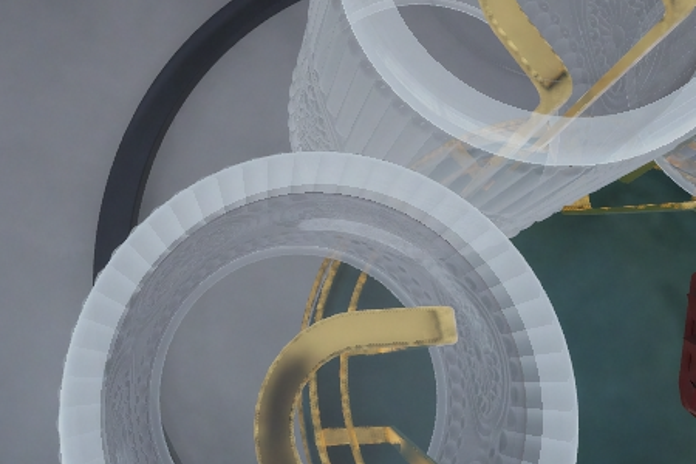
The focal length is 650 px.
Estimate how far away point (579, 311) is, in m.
0.245
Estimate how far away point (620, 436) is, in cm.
23.3
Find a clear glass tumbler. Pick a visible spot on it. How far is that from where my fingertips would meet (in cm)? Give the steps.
Where the fingertips would meet: at (302, 367), depth ≈ 7.4 cm
Clear glass tumbler: at (387, 401), depth ≈ 8.2 cm
Forward = object depth − fingertip depth = 8.2 − 7.4 = 0.8 cm
Right of the fingertips ≈ 1.1 cm
Down from the fingertips ≈ 0.7 cm
Distance = √(forward² + right² + down²) = √(0.8² + 1.1² + 0.7²) = 1.5 cm
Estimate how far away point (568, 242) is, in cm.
25.3
